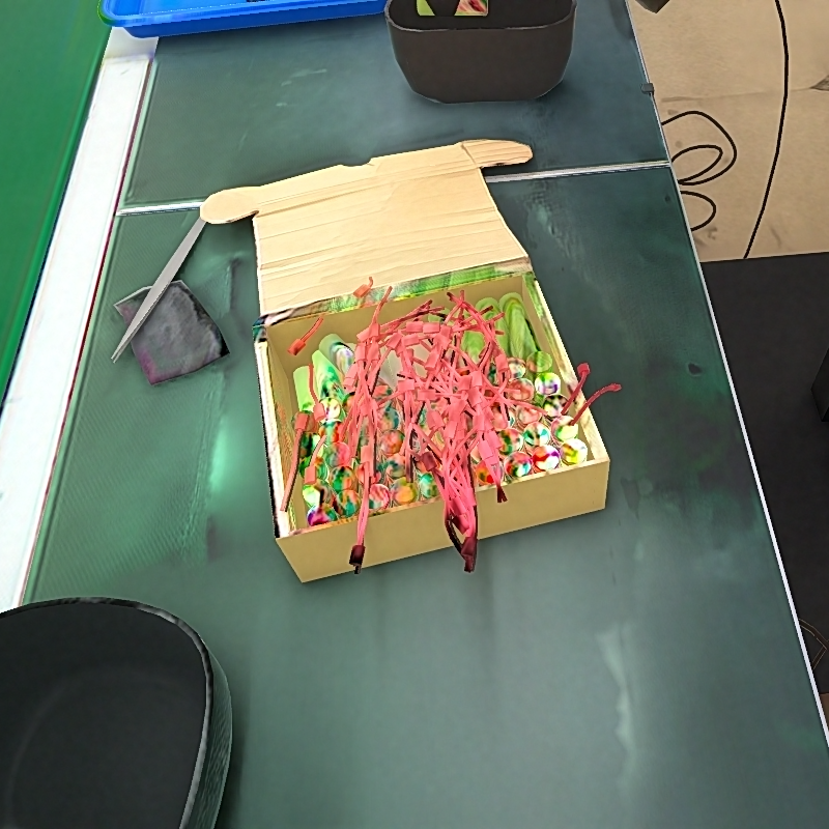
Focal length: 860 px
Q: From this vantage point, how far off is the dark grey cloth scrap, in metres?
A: About 0.539 m
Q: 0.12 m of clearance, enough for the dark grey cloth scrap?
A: Yes
